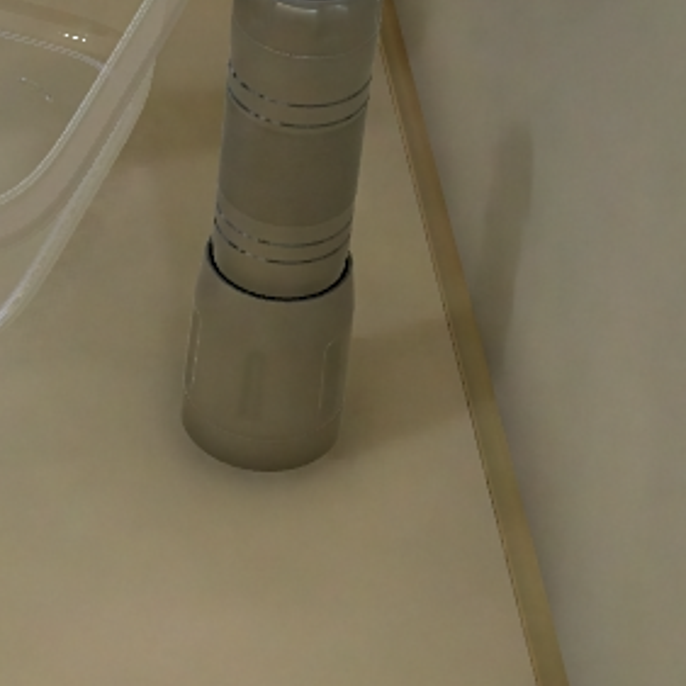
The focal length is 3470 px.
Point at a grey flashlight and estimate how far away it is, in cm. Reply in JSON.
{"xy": [246, 317], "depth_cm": 64.5}
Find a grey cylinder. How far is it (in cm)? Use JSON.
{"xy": [319, 6], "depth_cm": 60.5}
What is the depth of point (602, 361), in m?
0.597
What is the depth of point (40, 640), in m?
0.627
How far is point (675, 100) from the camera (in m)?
0.549
